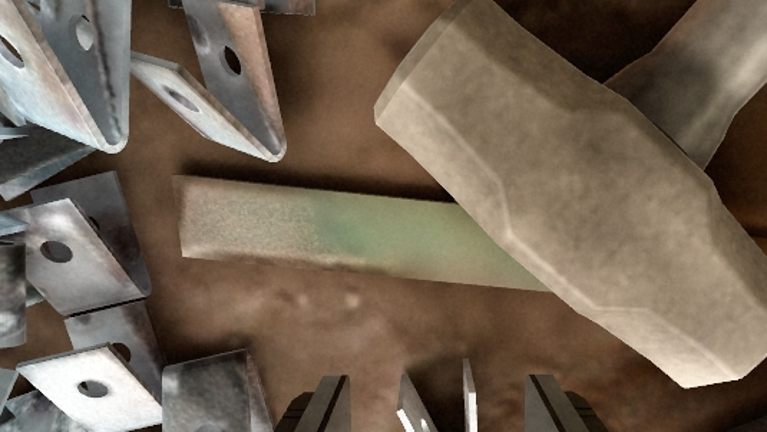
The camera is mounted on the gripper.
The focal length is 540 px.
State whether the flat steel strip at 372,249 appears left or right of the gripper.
Left.
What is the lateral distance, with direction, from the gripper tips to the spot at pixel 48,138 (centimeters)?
11.7 cm to the left.
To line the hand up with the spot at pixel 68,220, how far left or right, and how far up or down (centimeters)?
10.7 cm to the left, 5.2 cm up.
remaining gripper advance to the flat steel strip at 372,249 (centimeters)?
~3.3 cm.
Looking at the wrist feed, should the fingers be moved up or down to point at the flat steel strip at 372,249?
Up.
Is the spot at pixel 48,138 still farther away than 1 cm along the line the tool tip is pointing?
Yes.
